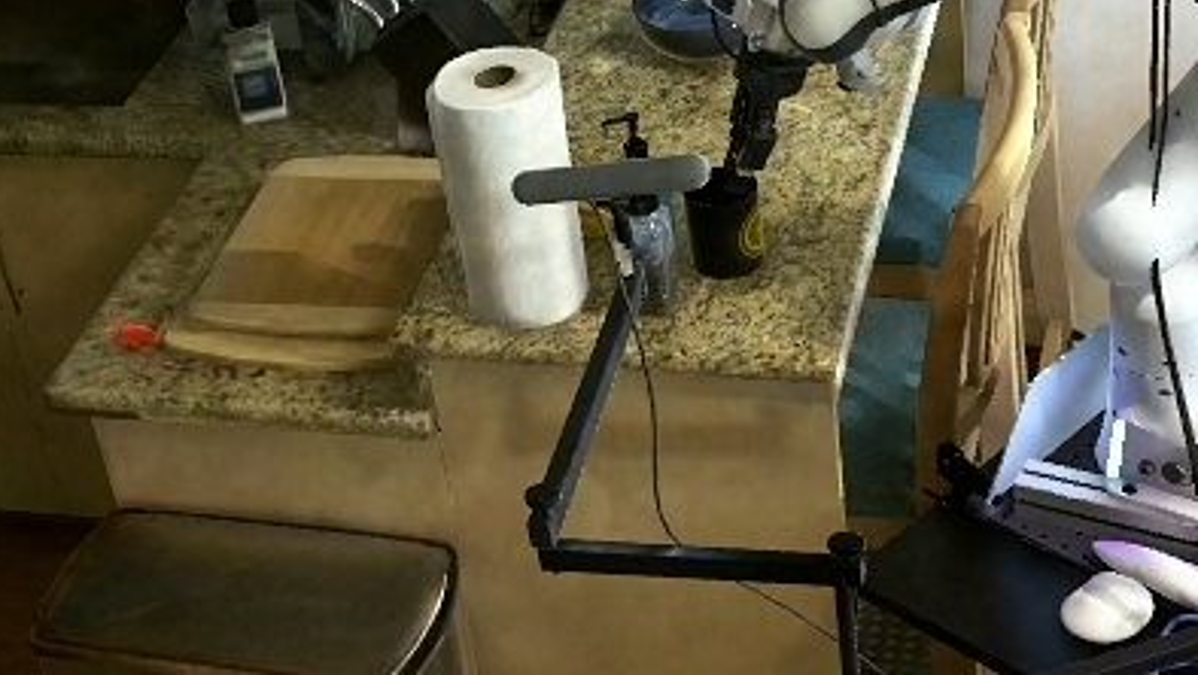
How much is the width of the white handheld controller at (1117, 597)?
a: 0.04 meters
b: 0.09 meters
c: 0.13 meters
d: 0.06 meters
-> b
How far is the white handheld controller at (1117, 597) from the cutting board at (266, 354)?
a: 2.03 meters
b: 1.01 meters
c: 4.09 meters
d: 8.24 meters
-> b
